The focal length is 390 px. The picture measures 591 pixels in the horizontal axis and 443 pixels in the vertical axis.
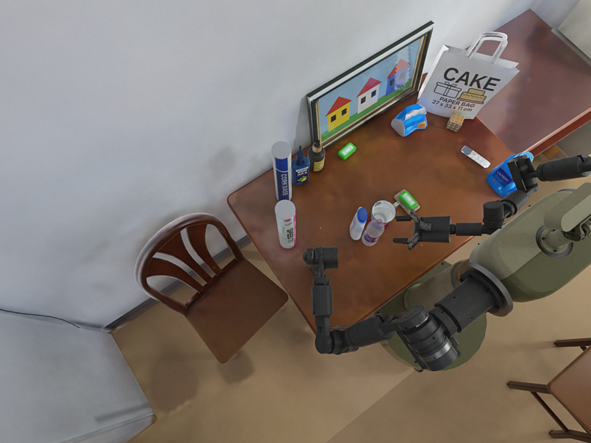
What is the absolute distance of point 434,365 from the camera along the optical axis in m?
0.976

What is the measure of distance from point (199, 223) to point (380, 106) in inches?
39.26

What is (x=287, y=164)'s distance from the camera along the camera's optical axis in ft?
4.646

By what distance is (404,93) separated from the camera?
188.4 centimetres

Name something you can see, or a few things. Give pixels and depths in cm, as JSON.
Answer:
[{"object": "white gift bag", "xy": [465, 85], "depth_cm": 168.2}, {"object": "blue tissue pack", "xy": [403, 132], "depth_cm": 180.4}, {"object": "patterned mug", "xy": [382, 210], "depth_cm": 168.3}, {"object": "dark wooden chair", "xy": [219, 324], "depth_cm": 190.5}]

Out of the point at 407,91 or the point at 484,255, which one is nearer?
the point at 484,255

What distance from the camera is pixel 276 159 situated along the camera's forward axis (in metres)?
1.380

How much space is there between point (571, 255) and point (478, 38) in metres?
0.931

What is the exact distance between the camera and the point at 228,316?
191.9 centimetres

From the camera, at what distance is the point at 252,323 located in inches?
75.05

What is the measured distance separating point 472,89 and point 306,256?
3.450ft

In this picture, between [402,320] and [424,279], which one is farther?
[424,279]

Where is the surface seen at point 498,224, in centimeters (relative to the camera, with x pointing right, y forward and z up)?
(66.7, 129.2, -1.0)

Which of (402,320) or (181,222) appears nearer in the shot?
(402,320)

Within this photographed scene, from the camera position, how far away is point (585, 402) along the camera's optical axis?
178.3cm

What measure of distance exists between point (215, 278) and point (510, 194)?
4.435 feet

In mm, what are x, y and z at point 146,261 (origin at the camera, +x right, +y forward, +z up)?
(-555, 1451, -149)

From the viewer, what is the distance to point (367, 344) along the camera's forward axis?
3.688 ft
